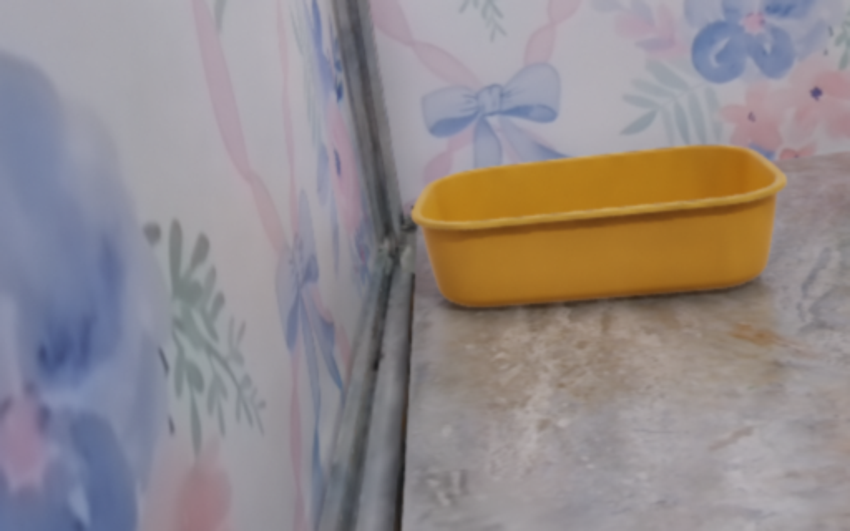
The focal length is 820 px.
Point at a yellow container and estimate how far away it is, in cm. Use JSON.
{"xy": [472, 234], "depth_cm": 52.5}
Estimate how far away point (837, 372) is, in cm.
41.3
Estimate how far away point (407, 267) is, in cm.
77.8
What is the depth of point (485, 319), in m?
0.541
